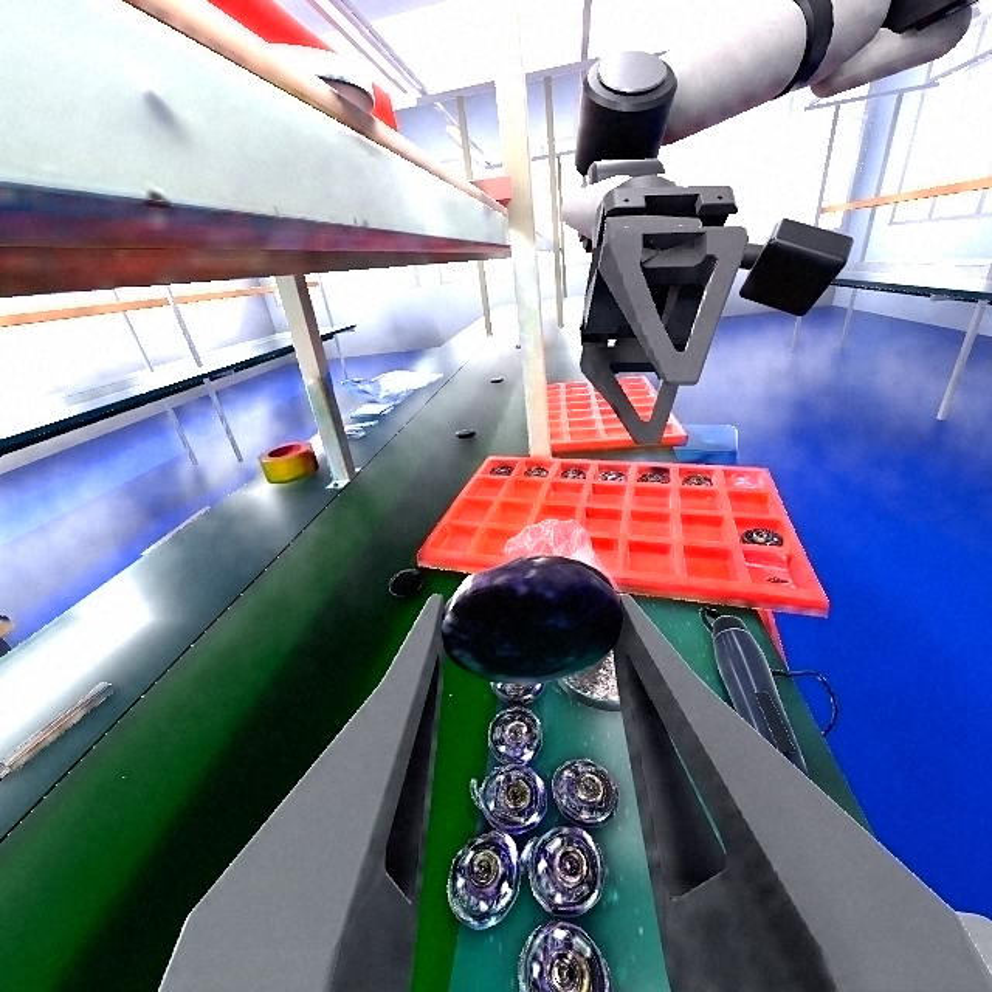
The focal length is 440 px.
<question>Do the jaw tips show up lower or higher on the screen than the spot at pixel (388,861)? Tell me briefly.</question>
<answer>The jaw tips are higher in the image.</answer>
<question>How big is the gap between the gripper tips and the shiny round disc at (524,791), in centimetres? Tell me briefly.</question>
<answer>The fingertips are 31.0 centimeters from the shiny round disc at (524,791).</answer>
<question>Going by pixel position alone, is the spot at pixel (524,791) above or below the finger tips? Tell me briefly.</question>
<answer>In the image, the spot at pixel (524,791) is below the finger tips.</answer>
